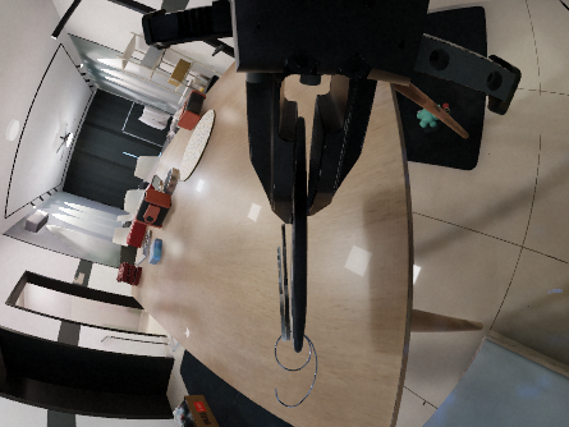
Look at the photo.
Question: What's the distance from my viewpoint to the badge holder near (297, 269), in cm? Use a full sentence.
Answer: The z-distance from the camera to the badge holder near (297, 269) is 9.2 cm.

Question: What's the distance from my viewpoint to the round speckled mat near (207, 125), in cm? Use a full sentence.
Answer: The z-distance from the camera to the round speckled mat near (207, 125) is 57.6 cm.

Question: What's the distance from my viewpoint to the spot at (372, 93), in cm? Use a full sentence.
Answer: The z-distance from the camera to the spot at (372, 93) is 6.7 cm.

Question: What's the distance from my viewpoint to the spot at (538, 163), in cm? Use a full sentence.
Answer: The z-distance from the camera to the spot at (538, 163) is 53.2 cm.

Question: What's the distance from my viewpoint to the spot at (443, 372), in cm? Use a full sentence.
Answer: The z-distance from the camera to the spot at (443, 372) is 61.8 cm.

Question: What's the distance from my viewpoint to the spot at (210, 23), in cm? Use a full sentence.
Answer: The z-distance from the camera to the spot at (210, 23) is 6.3 cm.

